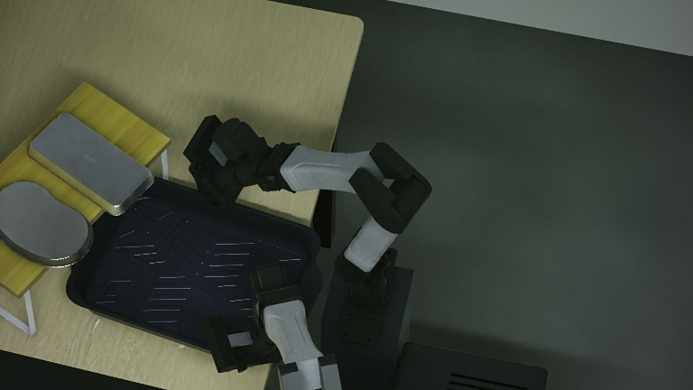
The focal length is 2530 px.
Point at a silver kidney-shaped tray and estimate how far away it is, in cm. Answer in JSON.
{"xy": [44, 223], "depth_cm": 432.2}
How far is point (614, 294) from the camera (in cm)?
533.6
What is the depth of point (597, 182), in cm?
548.4
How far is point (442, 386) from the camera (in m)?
4.482
